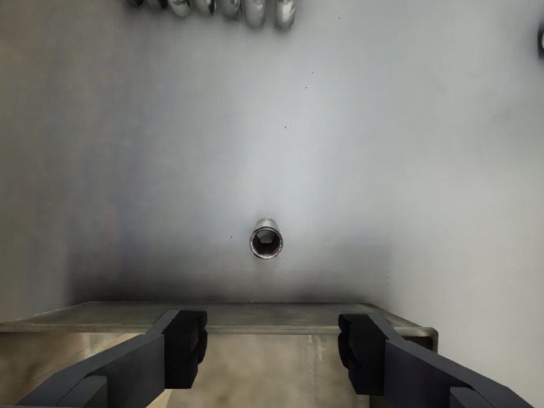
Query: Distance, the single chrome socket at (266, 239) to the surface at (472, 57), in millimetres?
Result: approx. 193 mm
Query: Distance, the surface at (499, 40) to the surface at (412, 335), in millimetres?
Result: approx. 206 mm
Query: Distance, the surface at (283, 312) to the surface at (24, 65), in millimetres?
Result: approx. 260 mm
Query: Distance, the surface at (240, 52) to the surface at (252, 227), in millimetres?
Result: approx. 128 mm
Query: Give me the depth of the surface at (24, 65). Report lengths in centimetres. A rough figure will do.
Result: approx. 15 cm
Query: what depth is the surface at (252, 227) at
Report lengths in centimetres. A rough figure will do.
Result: approx. 15 cm
